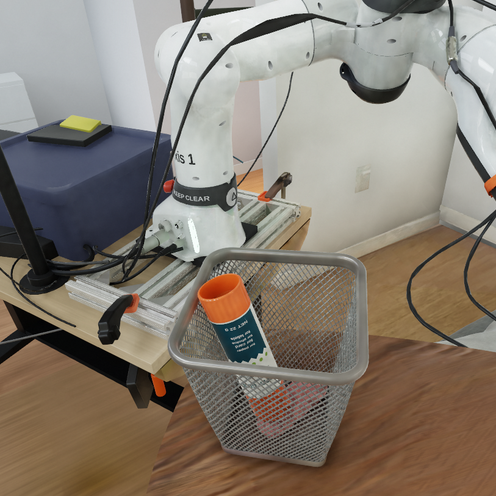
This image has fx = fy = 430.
sensor-to-mesh container @ (x=352, y=359) distance: 0.231 m
the mesh container @ (x=352, y=359) width across: 0.096 m
